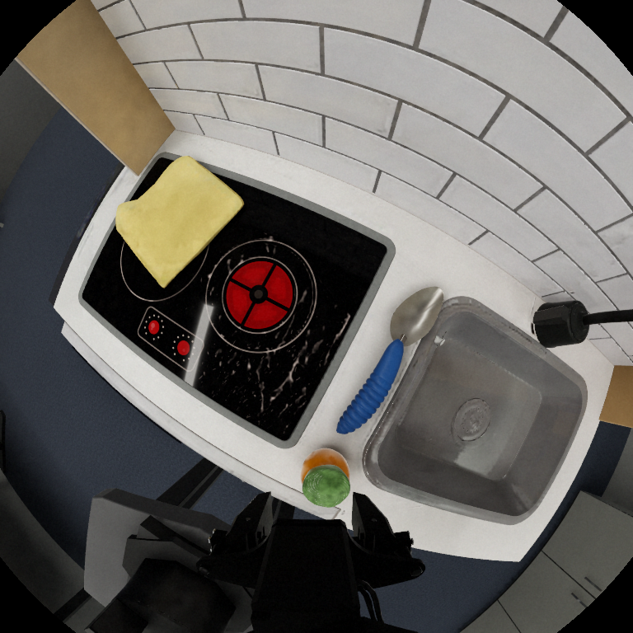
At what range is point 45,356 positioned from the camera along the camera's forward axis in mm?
1042

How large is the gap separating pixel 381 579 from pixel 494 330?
0.221 meters

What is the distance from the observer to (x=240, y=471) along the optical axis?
0.210m

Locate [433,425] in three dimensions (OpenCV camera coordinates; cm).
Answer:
(12.6, 11.7, 25.9)

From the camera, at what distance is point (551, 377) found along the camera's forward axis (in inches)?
8.66

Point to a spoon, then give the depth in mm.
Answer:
(408,315), 217 mm

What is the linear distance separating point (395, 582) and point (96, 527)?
35.1 centimetres

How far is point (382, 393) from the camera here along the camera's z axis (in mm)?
194

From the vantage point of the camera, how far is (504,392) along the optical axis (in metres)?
0.259

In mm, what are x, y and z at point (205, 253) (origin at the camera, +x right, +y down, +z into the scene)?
(-99, -56, 226)

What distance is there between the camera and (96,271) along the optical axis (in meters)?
0.230

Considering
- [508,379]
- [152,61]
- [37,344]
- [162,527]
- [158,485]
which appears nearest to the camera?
[152,61]

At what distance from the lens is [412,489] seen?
7.87 inches

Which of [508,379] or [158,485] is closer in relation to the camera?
[508,379]

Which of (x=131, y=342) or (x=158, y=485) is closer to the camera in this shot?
(x=131, y=342)

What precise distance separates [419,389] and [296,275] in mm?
170

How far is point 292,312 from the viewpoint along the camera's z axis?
218 millimetres

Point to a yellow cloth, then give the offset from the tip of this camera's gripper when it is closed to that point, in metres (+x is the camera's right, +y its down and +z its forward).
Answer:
(186, 218), offset (-0.118, -0.213, 0.079)

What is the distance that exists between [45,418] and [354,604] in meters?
2.006
